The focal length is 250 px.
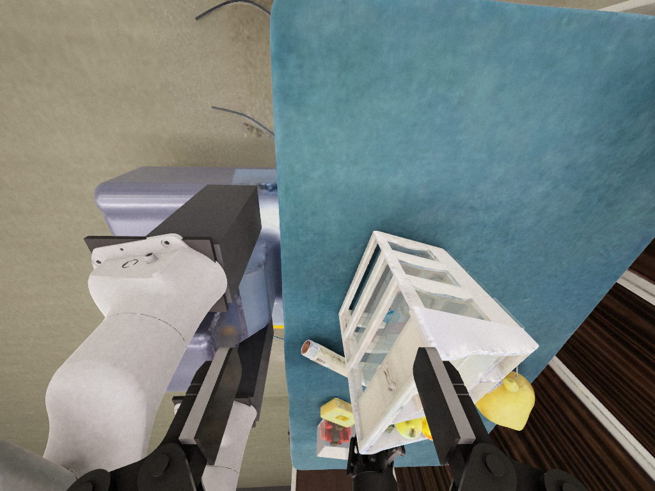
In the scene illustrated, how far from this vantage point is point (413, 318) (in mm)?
267

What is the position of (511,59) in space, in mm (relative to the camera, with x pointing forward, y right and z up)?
(313, 232, 235)

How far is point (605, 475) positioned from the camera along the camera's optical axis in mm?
782

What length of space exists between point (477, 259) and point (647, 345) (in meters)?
0.673

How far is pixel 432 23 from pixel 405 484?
173.9 cm

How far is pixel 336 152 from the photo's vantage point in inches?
14.25

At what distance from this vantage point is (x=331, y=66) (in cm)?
30.8

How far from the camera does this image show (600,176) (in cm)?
39.9

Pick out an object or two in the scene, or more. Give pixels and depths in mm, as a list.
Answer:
- long white cylinder (320, 357): 555 mm
- white drawer organizer (420, 293): 323 mm
- yellow block (329, 409): 690 mm

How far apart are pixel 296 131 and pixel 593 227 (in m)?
0.550

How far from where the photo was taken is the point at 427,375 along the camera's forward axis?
105mm

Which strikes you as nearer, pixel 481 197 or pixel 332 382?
pixel 481 197

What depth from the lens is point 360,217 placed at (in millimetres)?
418

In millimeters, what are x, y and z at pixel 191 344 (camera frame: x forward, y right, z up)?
(527, -289, -210)

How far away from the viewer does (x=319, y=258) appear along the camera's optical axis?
45.8 cm

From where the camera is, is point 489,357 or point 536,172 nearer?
point 489,357

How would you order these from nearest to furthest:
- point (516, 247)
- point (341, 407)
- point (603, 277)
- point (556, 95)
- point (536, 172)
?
1. point (556, 95)
2. point (536, 172)
3. point (516, 247)
4. point (603, 277)
5. point (341, 407)

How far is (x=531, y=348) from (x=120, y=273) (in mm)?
553
